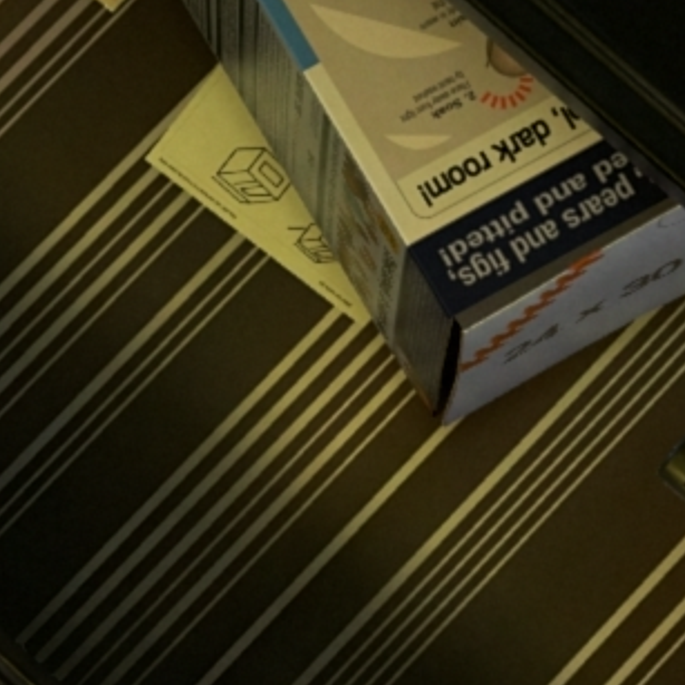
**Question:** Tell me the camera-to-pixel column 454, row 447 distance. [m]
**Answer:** 1.6

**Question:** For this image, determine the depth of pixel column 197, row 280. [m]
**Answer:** 1.6

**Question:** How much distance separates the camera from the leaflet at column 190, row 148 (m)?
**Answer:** 1.6

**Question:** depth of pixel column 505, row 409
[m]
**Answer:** 1.6

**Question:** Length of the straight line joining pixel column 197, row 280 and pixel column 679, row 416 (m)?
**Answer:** 0.2

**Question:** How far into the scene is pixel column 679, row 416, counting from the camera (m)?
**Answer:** 1.6

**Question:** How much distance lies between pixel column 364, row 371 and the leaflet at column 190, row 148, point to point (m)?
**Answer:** 0.1

